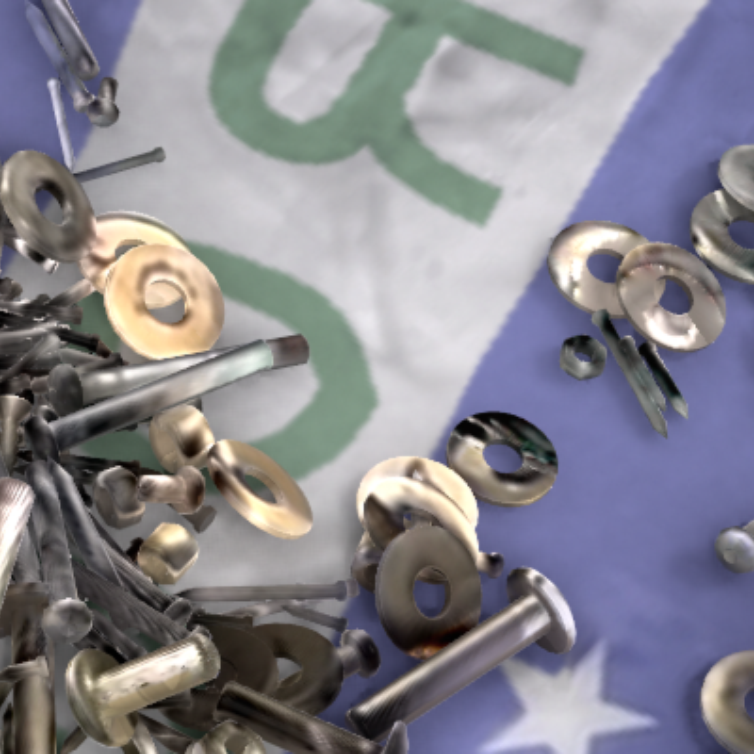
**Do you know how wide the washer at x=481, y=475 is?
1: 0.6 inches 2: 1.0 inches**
1: 0.6 inches

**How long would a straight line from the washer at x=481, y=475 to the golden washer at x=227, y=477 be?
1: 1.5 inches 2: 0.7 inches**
1: 1.5 inches

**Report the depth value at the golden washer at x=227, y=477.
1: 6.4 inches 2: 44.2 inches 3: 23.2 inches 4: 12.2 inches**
3: 23.2 inches

